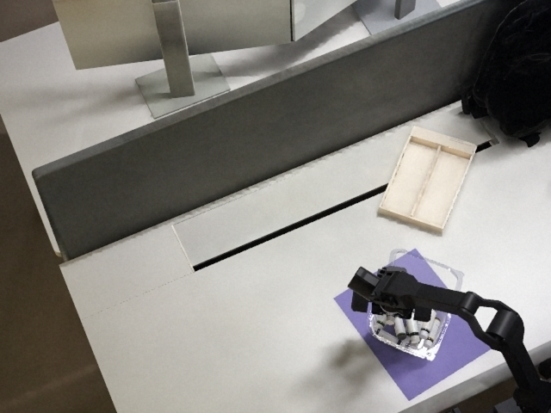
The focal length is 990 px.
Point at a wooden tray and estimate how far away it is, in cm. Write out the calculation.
Position in the image: (421, 179)
Endpoints: (396, 166), (458, 191)
Span in the image = √((458 − 396)² + (191 − 166)²) = 67 px
Real span ≈ 18.1 cm
Distance from the camera = focal length × real span ÷ span in the image = 990 × 18.1 ÷ 67 = 267.4 cm
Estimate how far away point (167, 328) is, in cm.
248.6
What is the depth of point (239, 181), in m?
2.65
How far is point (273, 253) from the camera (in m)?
2.58
